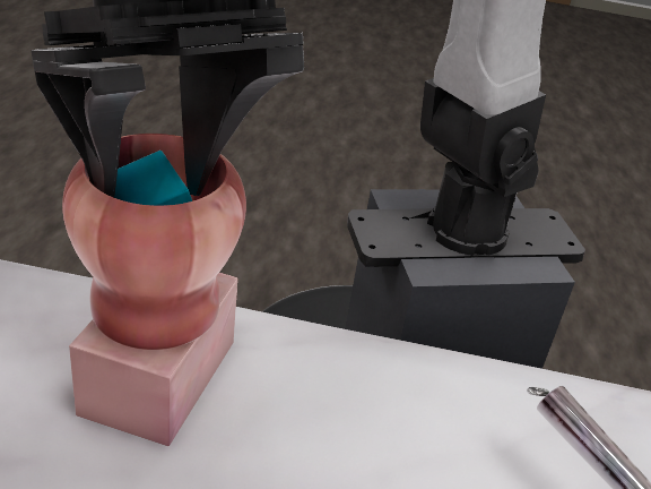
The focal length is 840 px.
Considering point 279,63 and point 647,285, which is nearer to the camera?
point 279,63

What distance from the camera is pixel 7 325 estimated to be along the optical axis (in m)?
0.556

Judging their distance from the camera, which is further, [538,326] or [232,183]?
[538,326]

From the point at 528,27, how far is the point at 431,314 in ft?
0.763

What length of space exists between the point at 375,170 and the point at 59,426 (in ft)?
5.862

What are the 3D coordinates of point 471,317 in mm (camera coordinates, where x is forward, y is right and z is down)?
(681, 120, 60)

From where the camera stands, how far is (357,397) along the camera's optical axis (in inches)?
21.31

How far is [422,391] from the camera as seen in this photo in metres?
0.553

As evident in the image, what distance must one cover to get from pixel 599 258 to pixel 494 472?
5.314 ft

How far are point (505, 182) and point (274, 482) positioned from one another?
292 millimetres

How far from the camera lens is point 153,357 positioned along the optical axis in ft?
1.533

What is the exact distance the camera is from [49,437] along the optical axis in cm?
48.5

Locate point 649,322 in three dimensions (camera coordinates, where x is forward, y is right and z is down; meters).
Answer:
(1.838, 0.717, 0.172)

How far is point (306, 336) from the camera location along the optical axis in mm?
584

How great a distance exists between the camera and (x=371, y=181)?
2.179 metres

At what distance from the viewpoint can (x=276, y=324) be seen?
593 mm

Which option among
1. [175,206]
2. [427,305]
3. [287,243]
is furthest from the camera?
[287,243]
